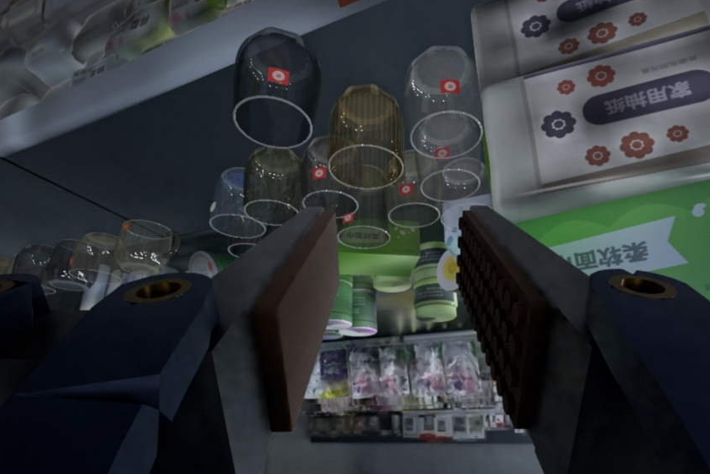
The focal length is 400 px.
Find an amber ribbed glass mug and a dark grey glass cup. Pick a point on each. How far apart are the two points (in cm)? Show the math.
Amber ribbed glass mug: at (360, 138), depth: about 41.9 cm
Dark grey glass cup: at (277, 69), depth: about 36.4 cm
Difference across the image: about 8.3 cm
Depth difference = 41.9 - 36.4 = 5.5 cm
Distance = sqrt(difference across the image^2 + depth difference^2) = sqrt(8.3^2 + 5.5^2) = 10.0 cm
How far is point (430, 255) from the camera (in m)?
0.93
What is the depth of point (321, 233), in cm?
8.0
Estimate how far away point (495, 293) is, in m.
0.07
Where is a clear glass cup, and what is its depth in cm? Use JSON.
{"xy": [435, 105], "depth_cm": 38.1}
